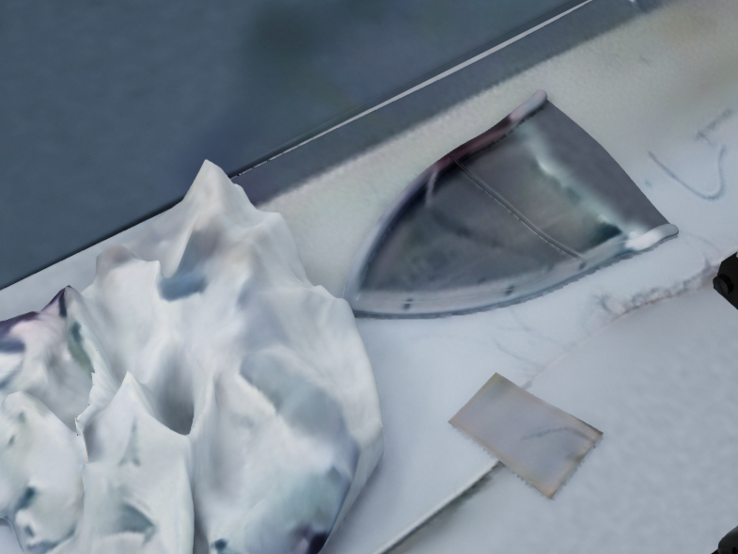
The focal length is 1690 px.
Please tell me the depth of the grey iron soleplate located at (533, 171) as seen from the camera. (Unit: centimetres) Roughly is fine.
110 centimeters
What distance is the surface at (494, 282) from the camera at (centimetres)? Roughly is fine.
104 centimeters
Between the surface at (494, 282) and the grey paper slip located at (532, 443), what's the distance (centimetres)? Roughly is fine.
12 centimeters
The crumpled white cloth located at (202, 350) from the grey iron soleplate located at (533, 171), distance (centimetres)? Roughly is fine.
28 centimeters
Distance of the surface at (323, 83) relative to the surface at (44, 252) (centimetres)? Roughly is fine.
23 centimeters
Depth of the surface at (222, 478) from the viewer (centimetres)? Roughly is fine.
91 centimeters
